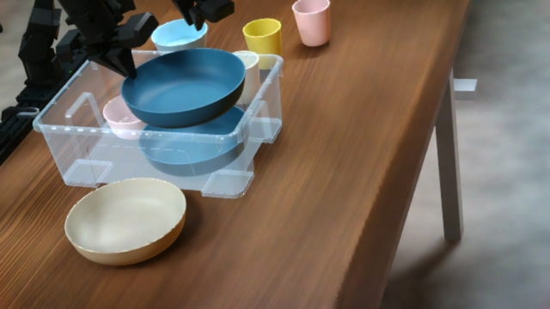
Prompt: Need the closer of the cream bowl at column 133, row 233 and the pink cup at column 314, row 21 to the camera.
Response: The cream bowl

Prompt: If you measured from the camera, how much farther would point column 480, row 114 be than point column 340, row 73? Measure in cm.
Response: Roughly 115 centimeters

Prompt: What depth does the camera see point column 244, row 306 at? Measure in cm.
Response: Roughly 166 centimeters

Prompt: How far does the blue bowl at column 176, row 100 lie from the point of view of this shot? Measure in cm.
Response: Roughly 180 centimeters

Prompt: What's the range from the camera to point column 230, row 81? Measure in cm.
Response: Roughly 181 centimeters

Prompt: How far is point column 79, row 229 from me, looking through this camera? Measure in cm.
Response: Roughly 185 centimeters

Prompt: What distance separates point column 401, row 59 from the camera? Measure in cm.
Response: Roughly 220 centimeters

